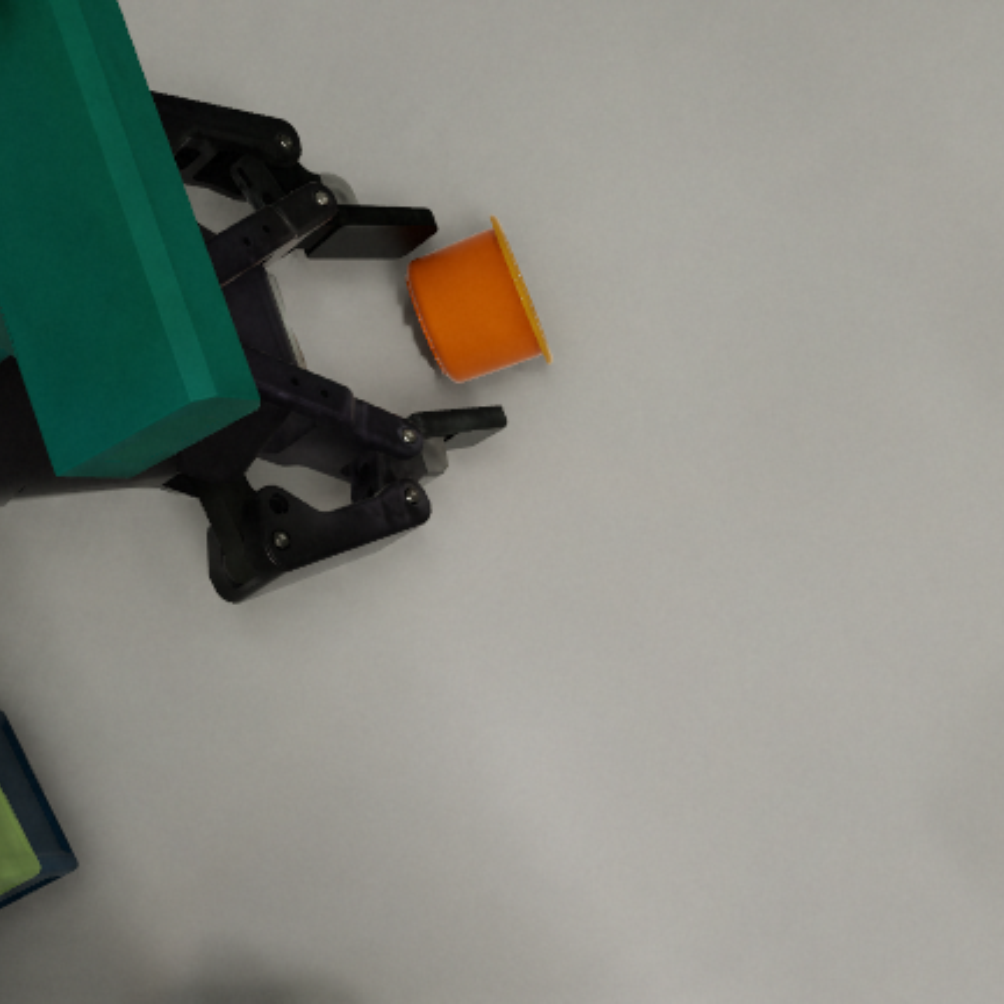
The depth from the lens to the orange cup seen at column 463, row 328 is 20 inches.
